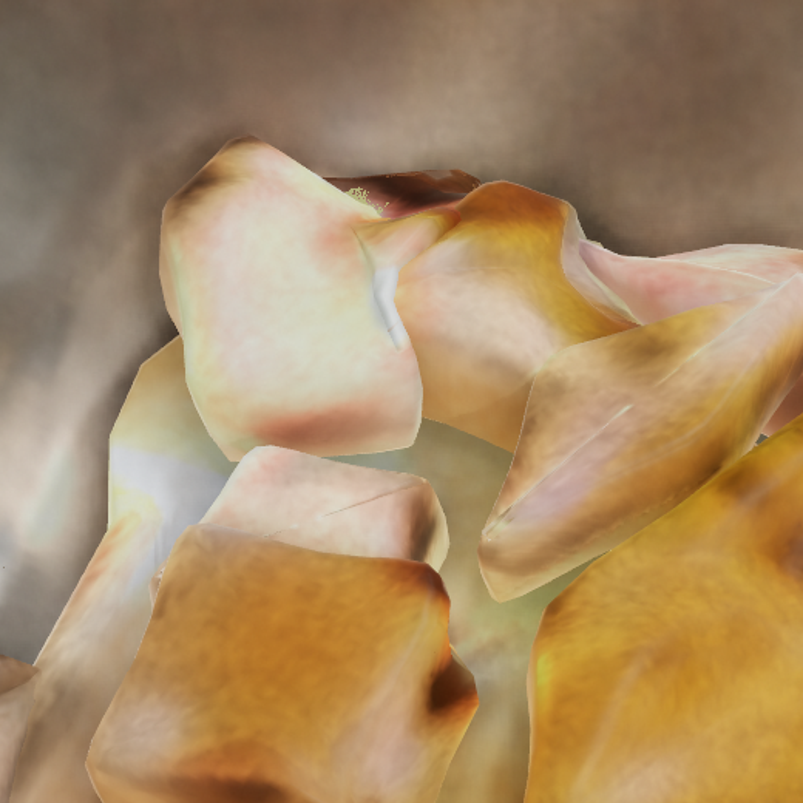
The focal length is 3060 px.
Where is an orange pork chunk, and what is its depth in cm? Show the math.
Position in the image: (269, 658)
Endpoints: (129, 670), (464, 732)
Size in the image = sqrt((464 - 129)**2 + (732 - 670)**2) = 341 px
Real size ~ 4.1 cm
Depth = focal length * real size / size in the image = 3060 * 4.1 / 341 = 36.8 cm
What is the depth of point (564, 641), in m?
0.370
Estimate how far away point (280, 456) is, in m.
0.392
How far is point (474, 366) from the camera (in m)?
0.397
